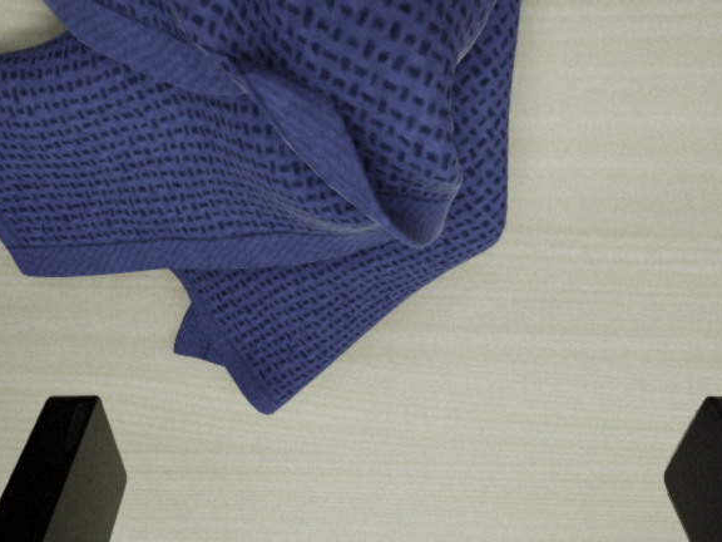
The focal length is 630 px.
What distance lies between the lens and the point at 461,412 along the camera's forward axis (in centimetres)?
30.6

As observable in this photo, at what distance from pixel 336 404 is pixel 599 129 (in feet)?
0.549

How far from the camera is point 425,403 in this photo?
0.302m

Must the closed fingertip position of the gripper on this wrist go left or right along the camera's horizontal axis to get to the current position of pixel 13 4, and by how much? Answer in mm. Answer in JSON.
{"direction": "left", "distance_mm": 109}

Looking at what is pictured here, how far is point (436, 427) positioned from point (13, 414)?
207mm

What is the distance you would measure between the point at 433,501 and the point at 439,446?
0.050m

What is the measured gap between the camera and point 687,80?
0.677 ft

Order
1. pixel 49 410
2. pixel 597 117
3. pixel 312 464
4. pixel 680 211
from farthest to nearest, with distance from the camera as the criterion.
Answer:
pixel 312 464 > pixel 680 211 > pixel 597 117 > pixel 49 410

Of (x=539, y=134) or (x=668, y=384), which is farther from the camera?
(x=668, y=384)

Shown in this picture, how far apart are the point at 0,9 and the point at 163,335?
0.453 feet

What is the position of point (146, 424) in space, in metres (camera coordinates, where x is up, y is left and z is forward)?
(-0.076, 0.106, 0.308)

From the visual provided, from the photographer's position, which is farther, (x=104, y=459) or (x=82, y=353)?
(x=82, y=353)

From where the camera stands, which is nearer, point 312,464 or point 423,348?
point 423,348

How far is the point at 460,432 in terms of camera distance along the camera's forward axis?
316mm

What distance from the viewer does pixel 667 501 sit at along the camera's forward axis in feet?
1.172

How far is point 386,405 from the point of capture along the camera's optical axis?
30.2 cm

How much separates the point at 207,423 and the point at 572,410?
17.7cm

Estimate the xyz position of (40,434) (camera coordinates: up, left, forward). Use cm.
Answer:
(-2.1, 4.2, 8.1)

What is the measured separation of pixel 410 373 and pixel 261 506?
0.134 metres

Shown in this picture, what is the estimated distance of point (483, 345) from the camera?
279mm

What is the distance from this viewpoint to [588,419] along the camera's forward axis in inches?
12.27

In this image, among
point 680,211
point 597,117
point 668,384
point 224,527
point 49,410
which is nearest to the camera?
point 49,410

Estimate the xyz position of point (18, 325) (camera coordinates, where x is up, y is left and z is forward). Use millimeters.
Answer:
(-23, 147, 265)

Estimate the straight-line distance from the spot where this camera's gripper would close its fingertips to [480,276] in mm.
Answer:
154

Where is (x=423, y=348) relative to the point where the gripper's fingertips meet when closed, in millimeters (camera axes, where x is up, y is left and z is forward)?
(-17, -22, 172)

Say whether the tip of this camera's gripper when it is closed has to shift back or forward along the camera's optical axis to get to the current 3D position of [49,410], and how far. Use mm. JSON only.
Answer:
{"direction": "back", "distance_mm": 22}

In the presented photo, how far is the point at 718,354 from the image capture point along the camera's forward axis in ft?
0.935
